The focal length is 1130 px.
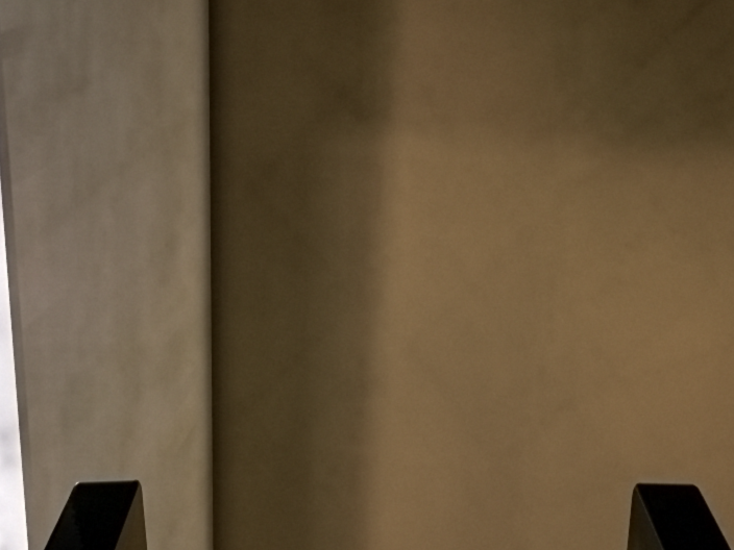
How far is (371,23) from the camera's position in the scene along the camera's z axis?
1.115 feet

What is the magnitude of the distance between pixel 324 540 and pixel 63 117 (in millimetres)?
210

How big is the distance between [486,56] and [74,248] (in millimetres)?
142

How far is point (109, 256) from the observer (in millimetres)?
283

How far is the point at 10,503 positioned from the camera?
9.70 inches

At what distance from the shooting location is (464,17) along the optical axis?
0.34m

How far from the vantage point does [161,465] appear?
0.34 meters

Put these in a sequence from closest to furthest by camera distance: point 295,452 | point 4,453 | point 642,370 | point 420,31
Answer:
point 4,453
point 420,31
point 642,370
point 295,452

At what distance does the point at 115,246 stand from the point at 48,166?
4.7 centimetres

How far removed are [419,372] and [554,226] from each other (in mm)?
67

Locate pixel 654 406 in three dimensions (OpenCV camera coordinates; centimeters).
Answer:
(9.4, 4.3, 36.7)

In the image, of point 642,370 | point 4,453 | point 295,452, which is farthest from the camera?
point 295,452

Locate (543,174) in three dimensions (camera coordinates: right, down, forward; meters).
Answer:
(0.054, -0.031, 0.347)

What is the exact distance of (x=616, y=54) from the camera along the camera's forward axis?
0.33m

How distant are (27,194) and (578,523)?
0.762 ft

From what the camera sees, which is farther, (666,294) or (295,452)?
(295,452)

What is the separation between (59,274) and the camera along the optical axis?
0.25m

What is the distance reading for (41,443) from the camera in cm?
25.2

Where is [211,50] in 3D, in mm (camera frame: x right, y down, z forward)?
(-48, -70, 350)

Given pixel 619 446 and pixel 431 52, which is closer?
pixel 431 52

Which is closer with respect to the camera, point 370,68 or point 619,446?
point 370,68

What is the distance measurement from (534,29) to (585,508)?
162 mm

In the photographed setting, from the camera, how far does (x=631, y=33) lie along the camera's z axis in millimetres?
329
